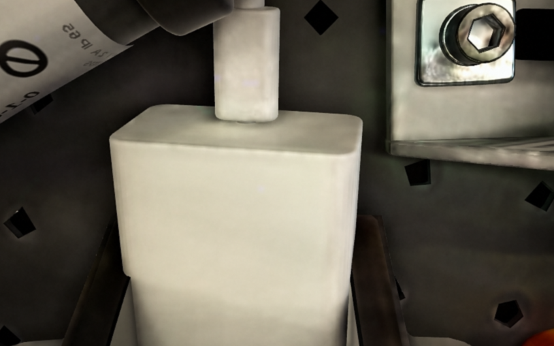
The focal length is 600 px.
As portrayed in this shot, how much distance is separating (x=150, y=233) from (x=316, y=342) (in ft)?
0.102

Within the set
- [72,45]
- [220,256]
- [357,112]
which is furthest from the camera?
[357,112]

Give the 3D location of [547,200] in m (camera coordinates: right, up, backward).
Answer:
(0.055, -0.006, -0.122)

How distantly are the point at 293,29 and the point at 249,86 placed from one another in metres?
0.027

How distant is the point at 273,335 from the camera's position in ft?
0.313

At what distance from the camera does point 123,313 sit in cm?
9.2

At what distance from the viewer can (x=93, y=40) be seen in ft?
0.236

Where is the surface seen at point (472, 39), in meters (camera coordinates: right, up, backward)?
(0.033, 0.023, -0.101)

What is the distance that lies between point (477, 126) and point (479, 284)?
0.034 metres

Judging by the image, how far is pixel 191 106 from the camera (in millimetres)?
105

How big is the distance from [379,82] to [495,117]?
0.022 m

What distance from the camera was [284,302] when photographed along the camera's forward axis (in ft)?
0.304

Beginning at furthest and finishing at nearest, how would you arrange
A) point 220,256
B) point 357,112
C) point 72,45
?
point 357,112
point 220,256
point 72,45

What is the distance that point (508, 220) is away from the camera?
121 mm

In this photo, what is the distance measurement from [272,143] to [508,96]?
0.049 metres

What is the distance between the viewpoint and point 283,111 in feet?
0.333

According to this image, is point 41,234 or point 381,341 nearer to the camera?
point 381,341

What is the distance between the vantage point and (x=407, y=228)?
12.1 centimetres

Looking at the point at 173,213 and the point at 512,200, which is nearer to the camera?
the point at 173,213

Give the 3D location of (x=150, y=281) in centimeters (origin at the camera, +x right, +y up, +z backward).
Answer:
(-2.0, -1.7, -9.6)

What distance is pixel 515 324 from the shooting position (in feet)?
0.408

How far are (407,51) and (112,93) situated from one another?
0.056 metres
